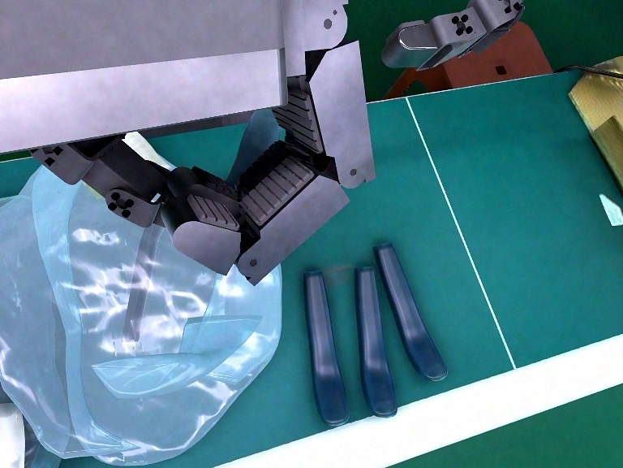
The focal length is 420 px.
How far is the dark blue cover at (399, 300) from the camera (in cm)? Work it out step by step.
Actual span ≈ 12.8 cm
Edges: (375, 245), (435, 380)
Apparent span = √((435 − 375)² + (380 − 245)²) = 148 px
Distance from the camera = focal length × actual span ÷ apparent span = 420 × 12.8 ÷ 148 = 36.3 cm
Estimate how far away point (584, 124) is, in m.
0.496
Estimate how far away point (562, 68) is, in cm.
52.3
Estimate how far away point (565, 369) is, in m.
0.398
